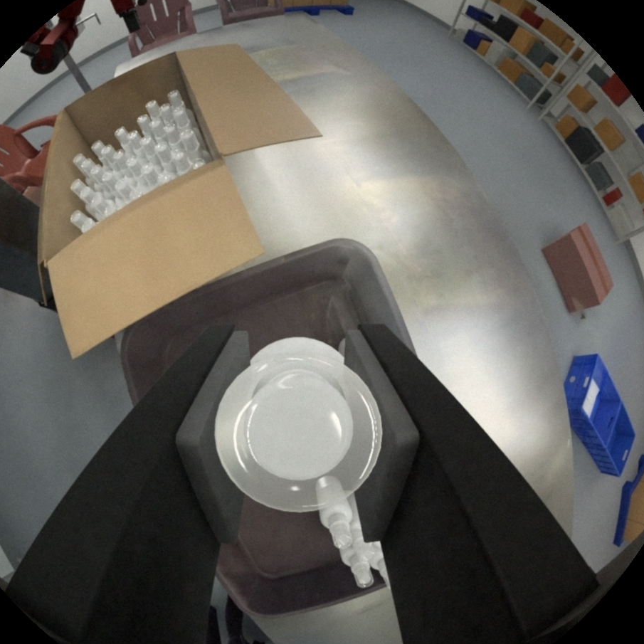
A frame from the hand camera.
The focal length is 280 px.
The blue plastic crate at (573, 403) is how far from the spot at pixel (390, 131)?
About 181.4 cm

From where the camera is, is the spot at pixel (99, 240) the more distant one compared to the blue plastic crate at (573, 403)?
No

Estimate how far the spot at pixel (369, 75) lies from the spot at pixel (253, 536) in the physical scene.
About 109.1 cm

